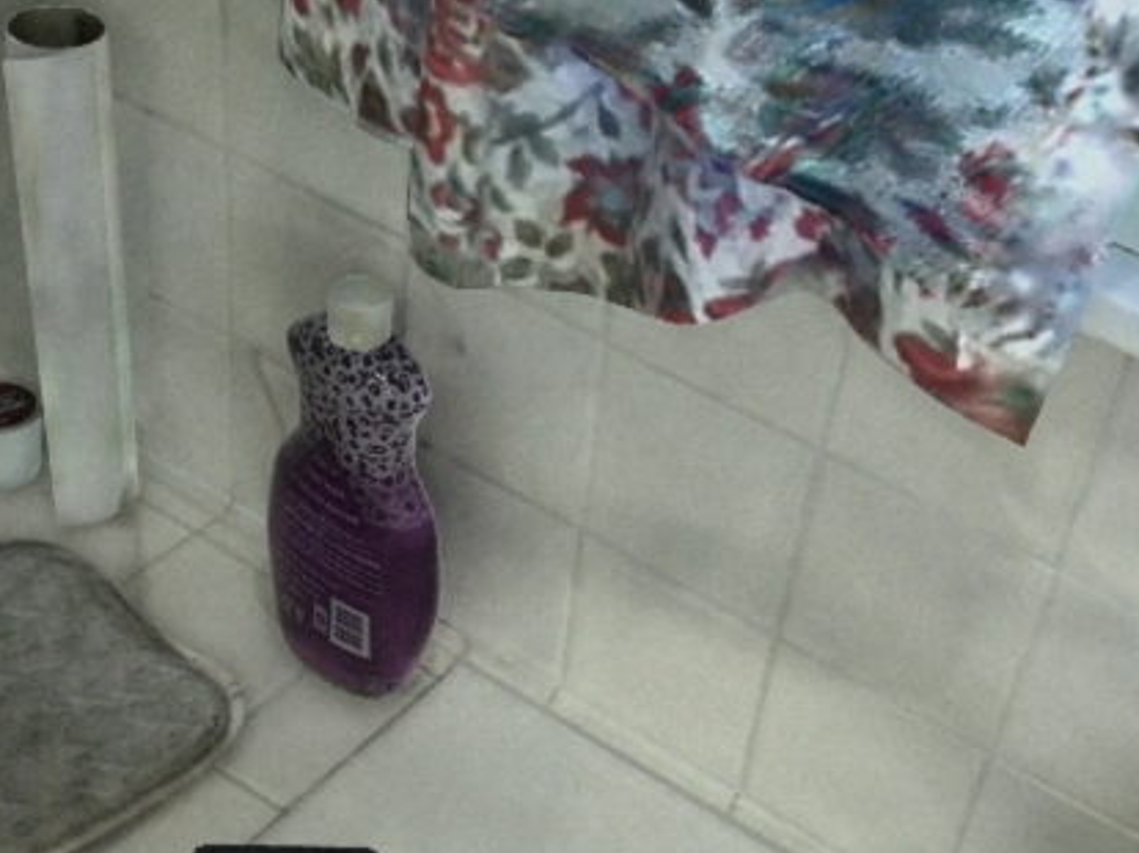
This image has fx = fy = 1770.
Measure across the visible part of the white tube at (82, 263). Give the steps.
Real span: about 4.9 cm
Edge pixels: (27, 268), (123, 261)
Span in pixels = sqrt((123 - 27)^2 + (268 - 261)^2) = 96 px
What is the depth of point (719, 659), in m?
0.84
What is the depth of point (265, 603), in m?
0.93
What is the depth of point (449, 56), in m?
0.60
